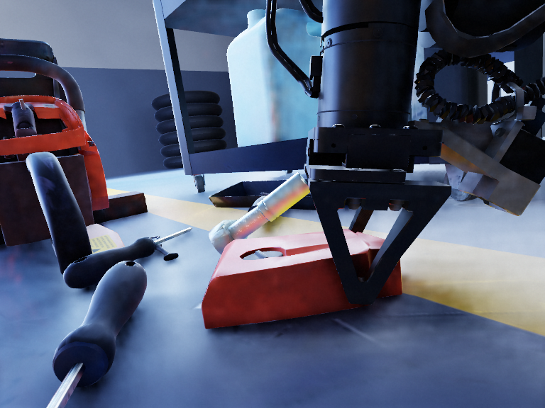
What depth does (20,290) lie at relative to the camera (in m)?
0.311

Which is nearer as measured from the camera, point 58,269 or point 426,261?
point 426,261

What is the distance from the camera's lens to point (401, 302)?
0.200 m

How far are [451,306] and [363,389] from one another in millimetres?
85

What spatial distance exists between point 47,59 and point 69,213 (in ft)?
1.416

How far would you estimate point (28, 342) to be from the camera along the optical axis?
0.212 m

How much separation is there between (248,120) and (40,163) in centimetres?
40.4

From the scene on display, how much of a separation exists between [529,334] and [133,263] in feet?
0.812

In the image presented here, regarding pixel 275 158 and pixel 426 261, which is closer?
pixel 426 261

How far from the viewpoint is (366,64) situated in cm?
18.2

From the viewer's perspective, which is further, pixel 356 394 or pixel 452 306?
pixel 452 306

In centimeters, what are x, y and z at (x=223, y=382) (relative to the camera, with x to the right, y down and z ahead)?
(-2.2, 8.1, 15.1)

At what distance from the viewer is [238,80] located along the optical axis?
680 mm

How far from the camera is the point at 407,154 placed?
0.546 ft

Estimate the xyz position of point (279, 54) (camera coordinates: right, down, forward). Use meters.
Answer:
(0.004, -0.096, 0.214)

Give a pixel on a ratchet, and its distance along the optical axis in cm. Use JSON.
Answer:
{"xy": [225, 236], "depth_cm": 29.9}

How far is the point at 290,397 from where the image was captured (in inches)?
5.39

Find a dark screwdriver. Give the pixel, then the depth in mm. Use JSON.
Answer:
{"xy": [96, 349], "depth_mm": 156}

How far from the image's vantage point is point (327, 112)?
199 millimetres
